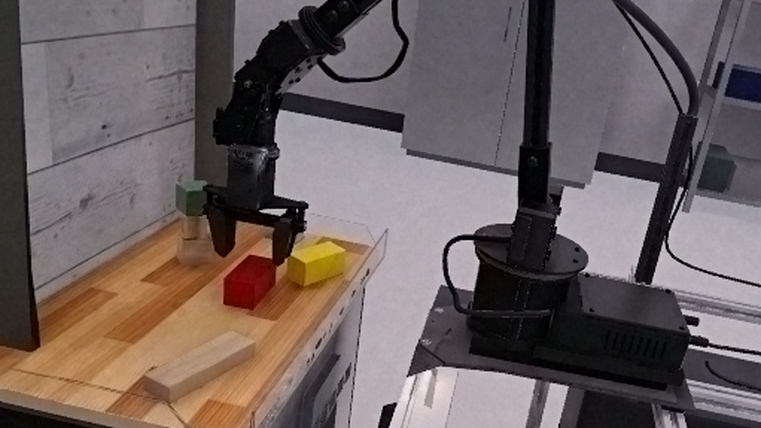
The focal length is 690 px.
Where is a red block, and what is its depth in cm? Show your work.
Pixel: (250, 285)
Edge pixels: (235, 268), (263, 296)
Span in pixels = √((263 - 235)² + (296 - 268)²) = 40 px
Physical span ≈ 3.8 cm
Depth = focal length × physical span / span in pixels = 690 × 3.8 / 40 = 65.5 cm
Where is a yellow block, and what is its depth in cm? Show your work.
Pixel: (300, 261)
Edge pixels: (286, 273), (345, 255)
Span in pixels = √((345 - 286)² + (273 - 255)²) = 62 px
Physical span ≈ 6.6 cm
Depth = focal length × physical span / span in pixels = 690 × 6.6 / 62 = 73.5 cm
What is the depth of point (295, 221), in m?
0.657
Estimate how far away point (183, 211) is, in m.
0.705
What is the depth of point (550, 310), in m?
0.591
